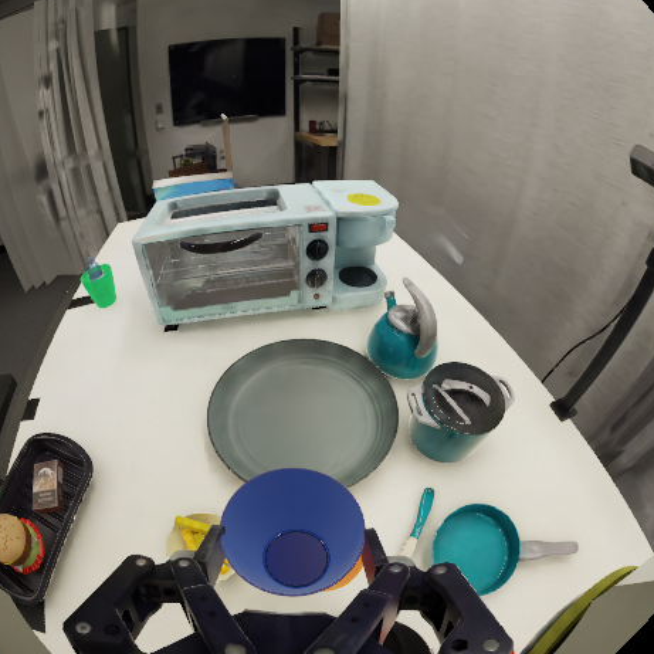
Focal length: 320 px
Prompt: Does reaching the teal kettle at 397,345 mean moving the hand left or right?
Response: Right for the teal kettle at 397,345.

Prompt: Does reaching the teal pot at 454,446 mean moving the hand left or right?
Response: Right for the teal pot at 454,446.

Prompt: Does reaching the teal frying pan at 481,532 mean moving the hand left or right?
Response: Right for the teal frying pan at 481,532.

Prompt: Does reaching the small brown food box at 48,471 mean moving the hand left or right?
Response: Left for the small brown food box at 48,471.

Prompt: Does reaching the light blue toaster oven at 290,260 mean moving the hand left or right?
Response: Left for the light blue toaster oven at 290,260.

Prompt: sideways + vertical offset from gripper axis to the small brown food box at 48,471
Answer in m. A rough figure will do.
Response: You'd move 0.35m to the left and 0.07m down.

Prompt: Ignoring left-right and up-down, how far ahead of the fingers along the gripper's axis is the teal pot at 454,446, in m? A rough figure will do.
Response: 0.17m from the fingertips.

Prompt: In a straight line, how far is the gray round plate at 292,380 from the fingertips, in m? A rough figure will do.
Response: My estimate: 0.32m.

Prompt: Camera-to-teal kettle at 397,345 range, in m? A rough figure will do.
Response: Maybe 0.45m.

